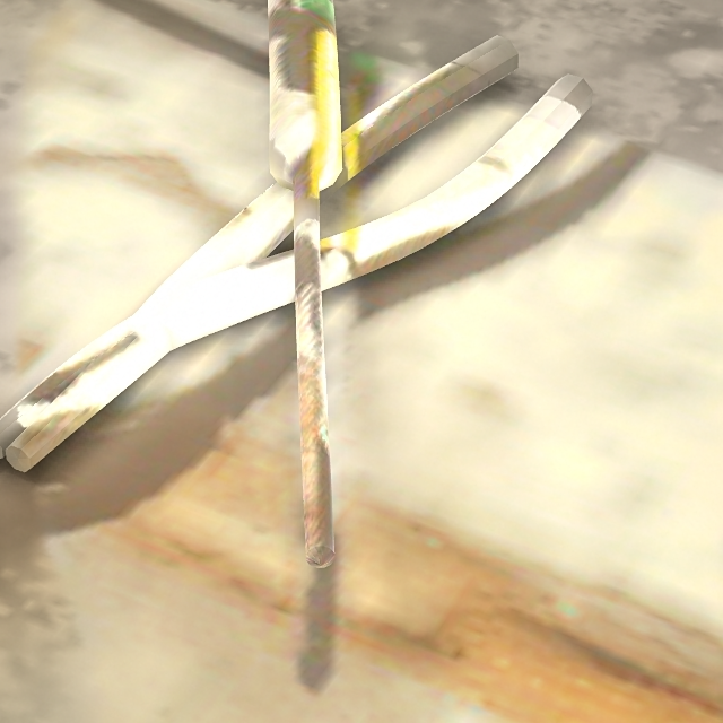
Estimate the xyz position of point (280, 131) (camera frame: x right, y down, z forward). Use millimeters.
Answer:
(-17, -49, 497)

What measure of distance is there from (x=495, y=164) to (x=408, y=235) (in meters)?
0.031

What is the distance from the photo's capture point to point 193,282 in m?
0.473

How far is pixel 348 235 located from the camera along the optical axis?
490mm

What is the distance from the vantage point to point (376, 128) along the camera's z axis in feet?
1.713

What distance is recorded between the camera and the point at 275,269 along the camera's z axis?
47.9 cm

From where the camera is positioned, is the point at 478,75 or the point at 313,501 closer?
the point at 313,501

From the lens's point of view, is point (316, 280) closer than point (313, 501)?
No

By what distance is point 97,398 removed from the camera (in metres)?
0.448

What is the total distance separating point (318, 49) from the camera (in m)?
0.523

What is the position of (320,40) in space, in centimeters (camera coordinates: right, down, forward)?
(-0.9, -7.3, 52.7)

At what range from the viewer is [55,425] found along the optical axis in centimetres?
44.0

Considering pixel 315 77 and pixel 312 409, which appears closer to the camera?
pixel 312 409

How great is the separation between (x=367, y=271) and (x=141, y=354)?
58mm

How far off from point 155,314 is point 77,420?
3.2 centimetres

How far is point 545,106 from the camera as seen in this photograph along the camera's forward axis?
0.531 metres
